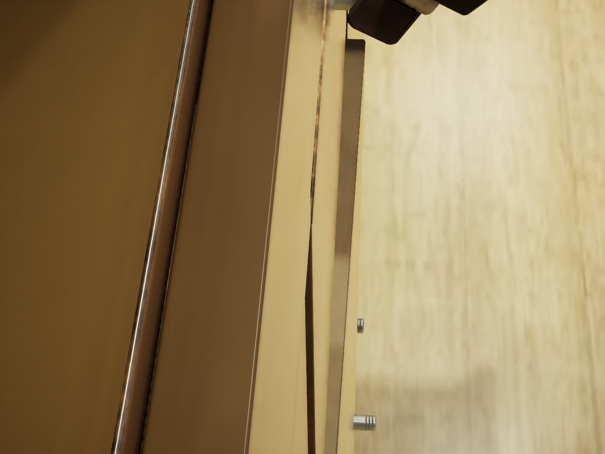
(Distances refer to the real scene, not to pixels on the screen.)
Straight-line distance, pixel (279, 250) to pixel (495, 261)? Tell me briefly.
The estimated distance from pixel (495, 261) to pixel (279, 250) is 1.39 m.

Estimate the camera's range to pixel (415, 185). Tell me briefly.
Measured from the camera, pixel (415, 185) is 1.73 m away.

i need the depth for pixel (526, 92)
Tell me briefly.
The picture puts pixel (526, 92) at a depth of 1.83 m.

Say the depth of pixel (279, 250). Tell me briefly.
In camera coordinates, pixel (279, 250) has a depth of 0.27 m.

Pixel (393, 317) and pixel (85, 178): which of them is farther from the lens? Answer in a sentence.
Of pixel (393, 317) and pixel (85, 178), the one with the larger depth is pixel (393, 317).

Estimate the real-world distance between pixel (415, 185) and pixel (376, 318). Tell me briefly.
The estimated distance from pixel (376, 318) to pixel (415, 185) is 0.21 m.

